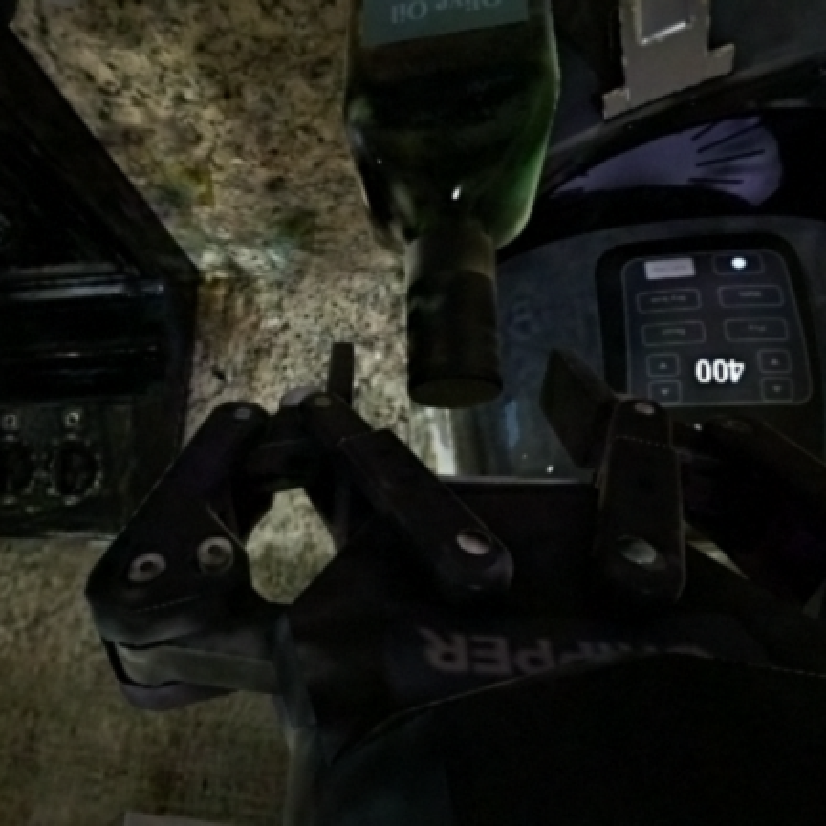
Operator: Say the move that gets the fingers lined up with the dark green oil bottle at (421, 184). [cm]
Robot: 1.0 cm to the left, 5.2 cm up
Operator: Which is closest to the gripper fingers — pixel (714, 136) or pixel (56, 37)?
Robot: pixel (714, 136)
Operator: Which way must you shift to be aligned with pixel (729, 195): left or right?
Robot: right
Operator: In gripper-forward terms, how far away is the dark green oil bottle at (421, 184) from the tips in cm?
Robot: 2.8 cm
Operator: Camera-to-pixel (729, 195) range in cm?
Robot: 36.5 cm
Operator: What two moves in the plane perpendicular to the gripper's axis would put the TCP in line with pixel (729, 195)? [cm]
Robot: 24.1 cm to the right, 1.9 cm up
